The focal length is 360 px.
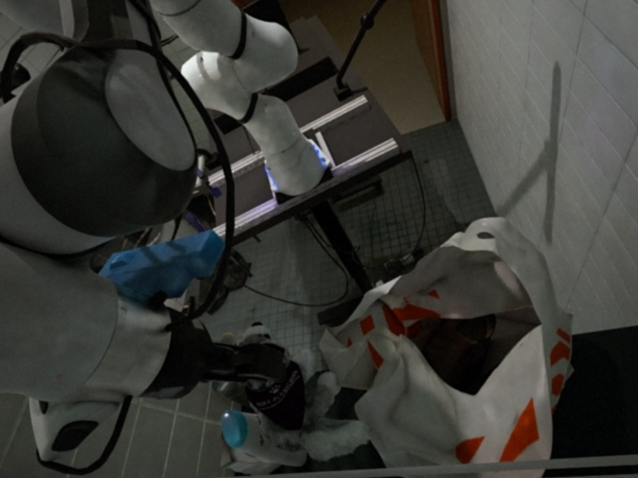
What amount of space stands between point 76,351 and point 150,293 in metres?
0.090

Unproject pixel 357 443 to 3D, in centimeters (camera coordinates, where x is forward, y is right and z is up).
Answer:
(38.7, 4.3, -22.6)

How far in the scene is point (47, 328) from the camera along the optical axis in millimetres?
213

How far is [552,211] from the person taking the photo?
3.244 ft

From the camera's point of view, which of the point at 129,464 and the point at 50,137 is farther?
the point at 129,464

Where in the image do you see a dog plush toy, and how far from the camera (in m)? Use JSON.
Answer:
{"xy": [271, 401], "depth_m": 0.412}

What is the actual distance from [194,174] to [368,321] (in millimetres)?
422

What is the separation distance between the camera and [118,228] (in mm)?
220

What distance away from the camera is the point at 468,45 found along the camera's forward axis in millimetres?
1520

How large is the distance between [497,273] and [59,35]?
567mm

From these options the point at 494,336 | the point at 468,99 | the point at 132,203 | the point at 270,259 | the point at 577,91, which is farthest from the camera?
the point at 270,259

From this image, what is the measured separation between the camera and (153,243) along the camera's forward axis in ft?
7.106

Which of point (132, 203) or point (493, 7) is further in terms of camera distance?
point (493, 7)

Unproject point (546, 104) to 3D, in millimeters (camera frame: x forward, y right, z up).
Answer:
(867, 561, 328)

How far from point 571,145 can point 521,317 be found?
43.6 centimetres

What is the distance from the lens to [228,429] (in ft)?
1.595

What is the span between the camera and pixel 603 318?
32.11 inches

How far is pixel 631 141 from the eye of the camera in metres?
0.566
